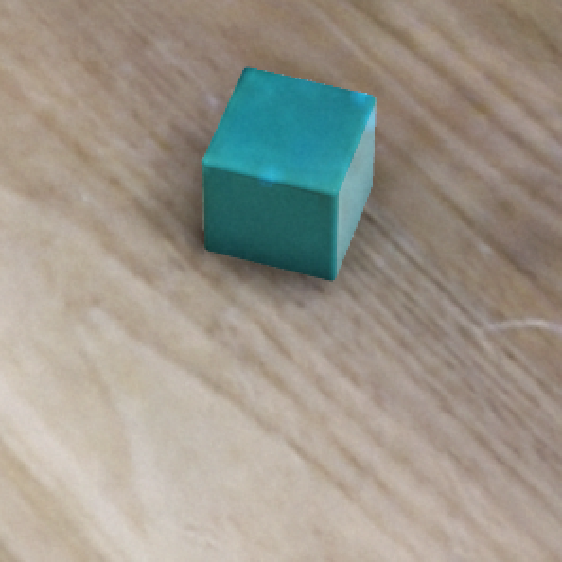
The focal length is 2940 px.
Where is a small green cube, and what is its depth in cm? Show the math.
Position in the image: (301, 184)
Endpoints: (265, 264), (309, 81)
Apparent span = sqrt((309 - 265)**2 + (264 - 81)**2) = 188 px
Actual span ~ 3.5 cm
Depth = focal length * actual span / apparent span = 2940 * 3.5 / 188 = 54.7 cm
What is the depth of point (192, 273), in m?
0.553
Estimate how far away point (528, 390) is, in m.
0.532
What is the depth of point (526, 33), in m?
0.592
